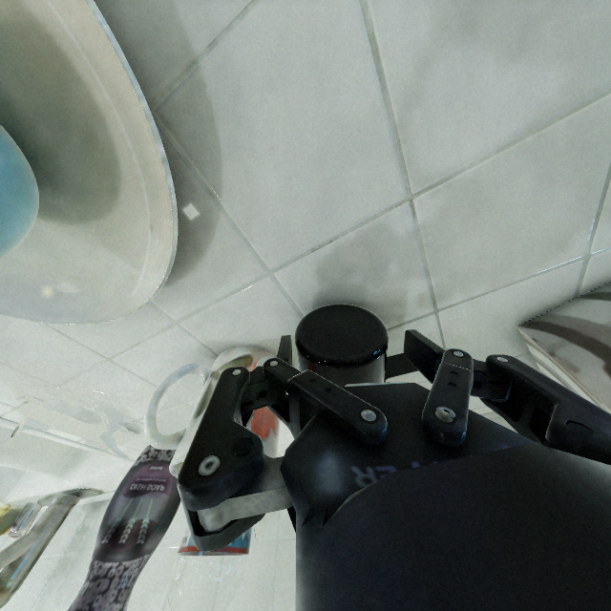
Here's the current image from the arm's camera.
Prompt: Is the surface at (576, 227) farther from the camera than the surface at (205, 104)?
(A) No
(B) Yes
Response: (B)

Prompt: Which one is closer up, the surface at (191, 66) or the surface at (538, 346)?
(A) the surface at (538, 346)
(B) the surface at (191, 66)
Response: (B)

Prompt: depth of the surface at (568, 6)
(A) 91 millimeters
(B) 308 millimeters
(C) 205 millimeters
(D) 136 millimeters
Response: (A)

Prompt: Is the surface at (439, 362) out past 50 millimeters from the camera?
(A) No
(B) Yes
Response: (B)

